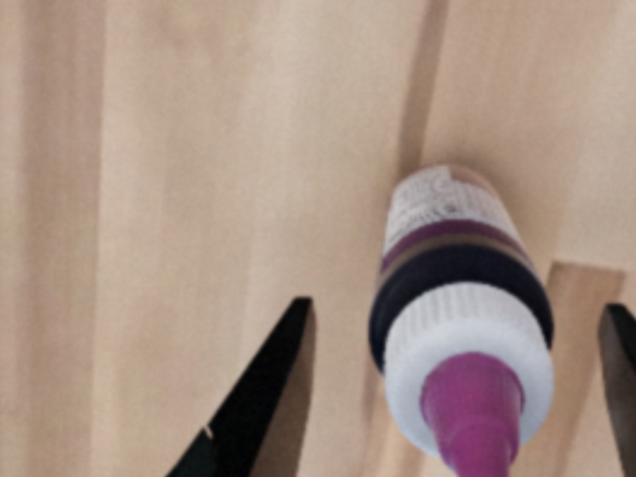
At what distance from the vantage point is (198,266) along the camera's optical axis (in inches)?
8.09

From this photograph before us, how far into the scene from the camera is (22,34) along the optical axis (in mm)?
191

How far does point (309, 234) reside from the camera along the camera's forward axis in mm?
197

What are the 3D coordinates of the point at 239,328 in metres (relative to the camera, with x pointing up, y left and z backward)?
(-0.028, 0.021, -0.210)

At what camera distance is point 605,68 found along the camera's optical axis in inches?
6.69

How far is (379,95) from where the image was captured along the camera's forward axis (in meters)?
0.182

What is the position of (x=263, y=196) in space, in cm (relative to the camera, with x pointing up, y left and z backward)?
(1.2, 1.3, -19.6)

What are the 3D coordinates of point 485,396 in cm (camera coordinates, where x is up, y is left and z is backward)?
(-2.2, -2.4, -8.9)

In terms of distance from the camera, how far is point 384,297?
0.118m

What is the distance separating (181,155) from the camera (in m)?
0.195

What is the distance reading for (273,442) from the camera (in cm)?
11.2

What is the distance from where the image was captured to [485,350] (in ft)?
0.317
